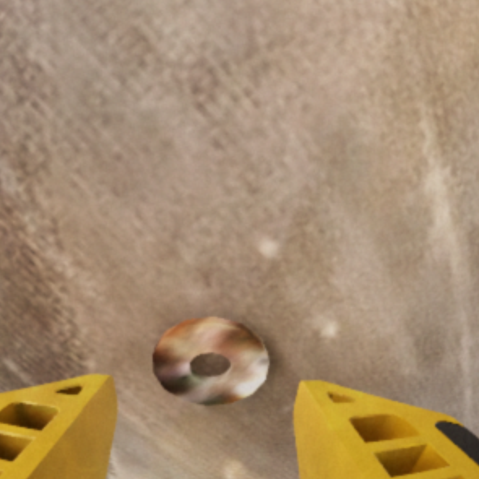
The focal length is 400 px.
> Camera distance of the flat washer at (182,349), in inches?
Approx. 3.8 in.
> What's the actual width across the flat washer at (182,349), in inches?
Approx. 1.2 in.
